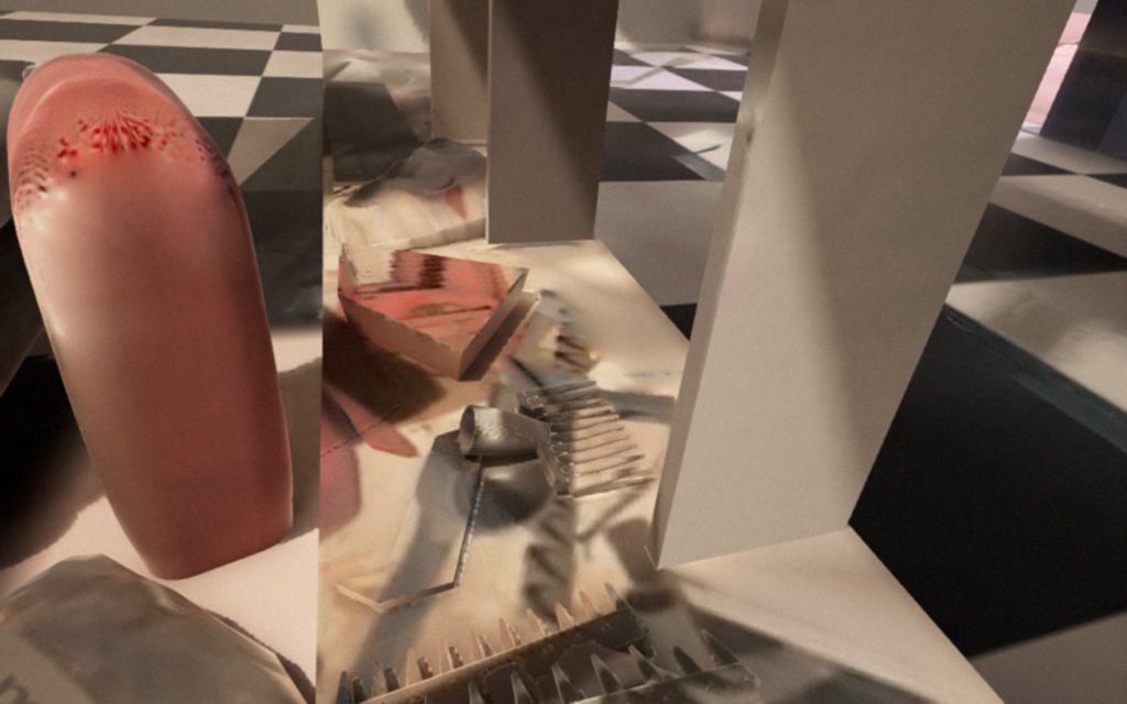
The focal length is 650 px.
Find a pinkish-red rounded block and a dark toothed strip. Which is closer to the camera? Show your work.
Pinkish-red rounded block: pixel (166, 276), depth ≈ 28.5 cm
Dark toothed strip: pixel (730, 691), depth ≈ 22.8 cm
Depths: 22.8 < 28.5
Closer to the camera: dark toothed strip
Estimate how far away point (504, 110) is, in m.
0.61
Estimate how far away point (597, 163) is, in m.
0.67
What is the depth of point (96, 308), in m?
0.28
